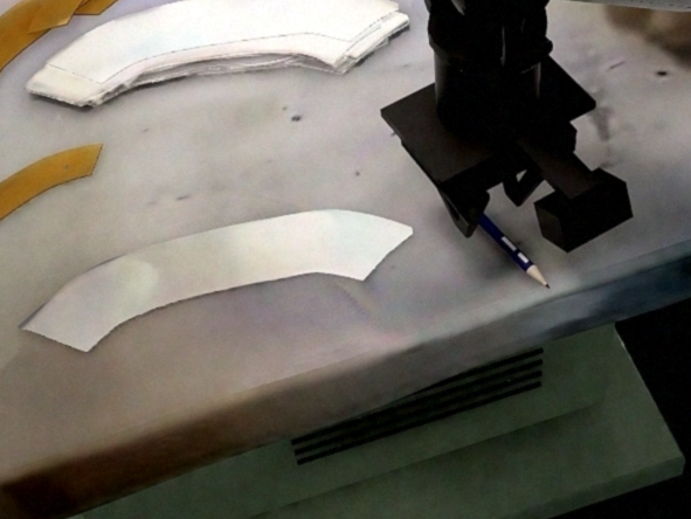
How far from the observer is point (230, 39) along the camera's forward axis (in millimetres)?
904

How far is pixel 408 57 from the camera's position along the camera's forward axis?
893mm

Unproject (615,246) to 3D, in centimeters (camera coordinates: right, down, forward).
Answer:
(17.0, -0.8, 77.9)

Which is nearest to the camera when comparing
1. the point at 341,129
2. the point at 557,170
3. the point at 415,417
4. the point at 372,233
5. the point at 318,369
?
the point at 557,170

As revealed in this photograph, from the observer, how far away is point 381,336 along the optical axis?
0.758 metres

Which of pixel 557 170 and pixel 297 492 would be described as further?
pixel 297 492

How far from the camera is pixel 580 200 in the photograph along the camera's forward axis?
2.097ft

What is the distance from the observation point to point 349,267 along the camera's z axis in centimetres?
78.9

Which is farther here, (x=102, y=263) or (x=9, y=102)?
(x=9, y=102)

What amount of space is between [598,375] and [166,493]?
0.529 metres

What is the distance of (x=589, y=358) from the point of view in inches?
56.76

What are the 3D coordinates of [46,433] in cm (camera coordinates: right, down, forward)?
(-18.2, 10.5, 74.2)

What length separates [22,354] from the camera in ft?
2.551

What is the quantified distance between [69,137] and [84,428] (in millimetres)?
241

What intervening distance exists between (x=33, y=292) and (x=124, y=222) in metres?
0.077

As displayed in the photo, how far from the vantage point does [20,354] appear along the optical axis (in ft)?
2.552

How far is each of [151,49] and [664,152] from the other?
1.229 feet

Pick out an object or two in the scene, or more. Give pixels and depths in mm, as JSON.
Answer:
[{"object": "blue pencil", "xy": [485, 222], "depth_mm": 790}, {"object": "curved white paper strip", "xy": [277, 248], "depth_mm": 803}]
